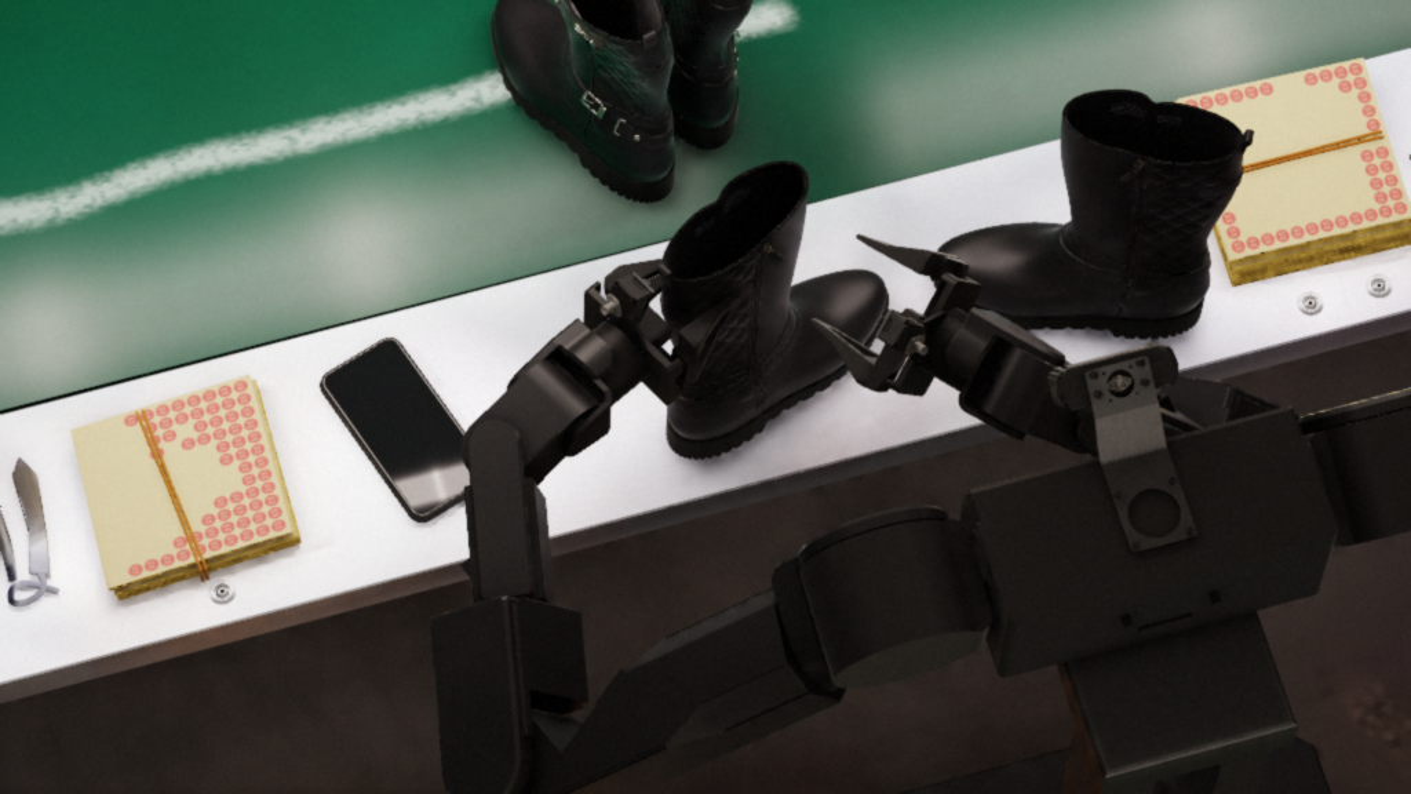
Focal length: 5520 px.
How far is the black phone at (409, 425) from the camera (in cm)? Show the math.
True size ≈ 8.1 cm
Edges: (366, 456), (443, 402)
Size in pixels = √((443 - 366)² + (456 - 402)²) = 94 px
Depth = focal length × true size / size in pixels = 5520 × 8.1 / 94 = 475.7 cm
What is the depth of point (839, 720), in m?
5.429
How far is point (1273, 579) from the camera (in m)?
4.178
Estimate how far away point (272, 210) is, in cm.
482.7
